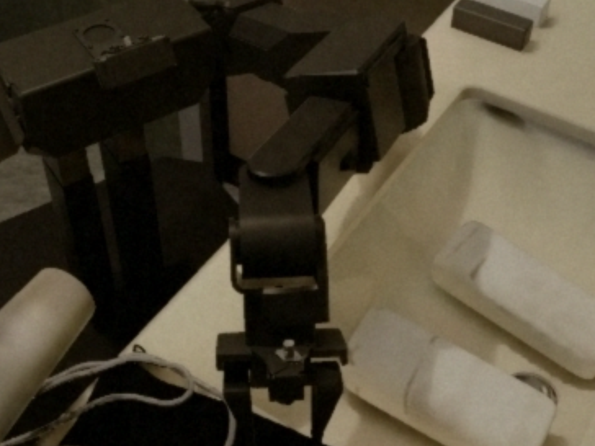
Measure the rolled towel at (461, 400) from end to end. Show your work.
Real size ≈ 21.6 cm
Edges: (350, 340), (542, 445)
Size in the image = √((542 − 350)² + (445 − 340)²) = 219 px
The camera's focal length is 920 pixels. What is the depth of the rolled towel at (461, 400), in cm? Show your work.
Distance from the camera = focal length × real size ÷ size in the image = 920 × 21.6 ÷ 219 = 90.7 cm
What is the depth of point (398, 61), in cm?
91.2
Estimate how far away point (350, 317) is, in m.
1.03
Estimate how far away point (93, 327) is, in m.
1.62
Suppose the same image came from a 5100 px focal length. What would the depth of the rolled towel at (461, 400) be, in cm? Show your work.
Distance from the camera = focal length × real size ÷ size in the image = 5100 × 21.6 ÷ 219 = 503.0 cm
